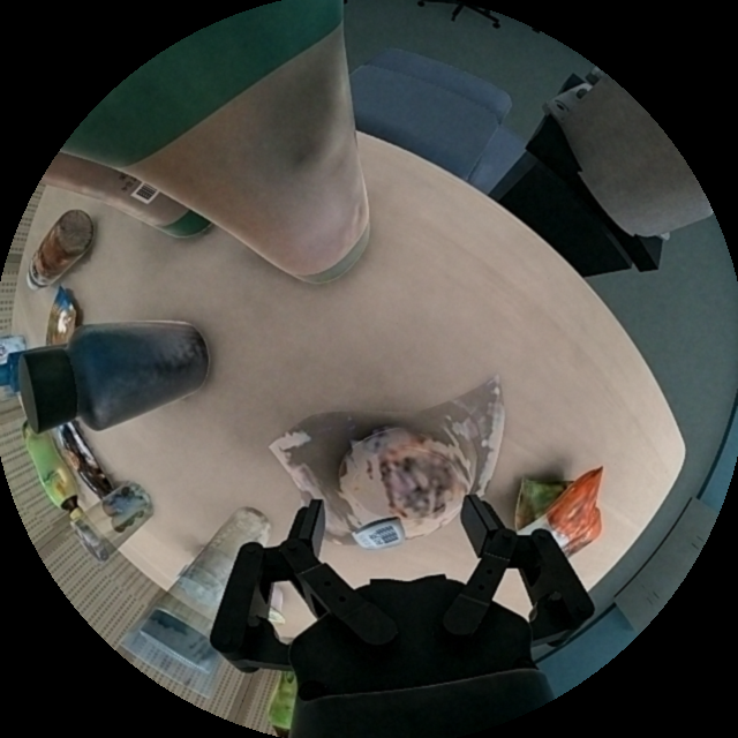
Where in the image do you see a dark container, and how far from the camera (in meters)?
(103,358), 0.077 meters

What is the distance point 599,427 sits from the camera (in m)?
0.174

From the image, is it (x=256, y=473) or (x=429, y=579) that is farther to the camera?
(x=256, y=473)

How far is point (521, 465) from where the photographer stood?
0.180m

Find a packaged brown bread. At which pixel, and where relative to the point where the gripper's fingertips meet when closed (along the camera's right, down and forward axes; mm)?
[393,496], offset (-1, -11, -8)

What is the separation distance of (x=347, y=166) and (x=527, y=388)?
0.181 meters

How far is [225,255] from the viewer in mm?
161

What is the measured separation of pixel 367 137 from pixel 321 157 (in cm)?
15.5

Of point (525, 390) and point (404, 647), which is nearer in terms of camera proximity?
point (404, 647)

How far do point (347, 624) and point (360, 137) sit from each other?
0.887 feet

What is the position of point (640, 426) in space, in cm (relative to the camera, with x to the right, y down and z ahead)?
(30.3, 6.4, 17.3)

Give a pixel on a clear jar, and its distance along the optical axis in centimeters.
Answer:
(132, 507), 17.0 centimeters

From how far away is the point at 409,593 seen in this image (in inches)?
2.83

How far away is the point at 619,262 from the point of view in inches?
6.25

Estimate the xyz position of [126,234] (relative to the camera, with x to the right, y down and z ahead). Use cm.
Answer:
(-24.6, -13.6, 15.7)

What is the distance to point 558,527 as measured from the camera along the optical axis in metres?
0.135

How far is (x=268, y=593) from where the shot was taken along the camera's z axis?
0.081 meters

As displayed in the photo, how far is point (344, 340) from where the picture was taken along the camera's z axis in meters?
0.169

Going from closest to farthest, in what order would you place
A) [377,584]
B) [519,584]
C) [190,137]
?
[190,137] < [377,584] < [519,584]

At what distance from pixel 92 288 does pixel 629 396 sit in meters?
0.586
